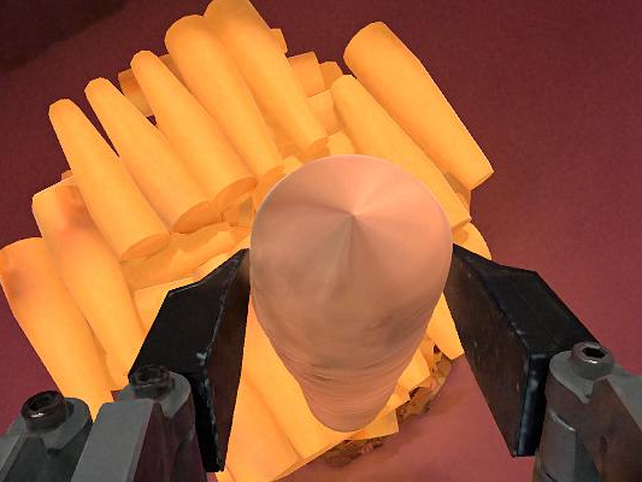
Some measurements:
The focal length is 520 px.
camera range to the orange carrot near (x=324, y=274):
10 cm.
camera range to the spot at pixel (x=147, y=37):
45 cm.
camera range to the spot at pixel (x=495, y=104):
39 cm.
camera range to the spot at pixel (x=354, y=403):
16 cm.
camera range to the spot at pixel (x=553, y=256):
32 cm.
camera range to the spot at pixel (x=82, y=97):
45 cm.
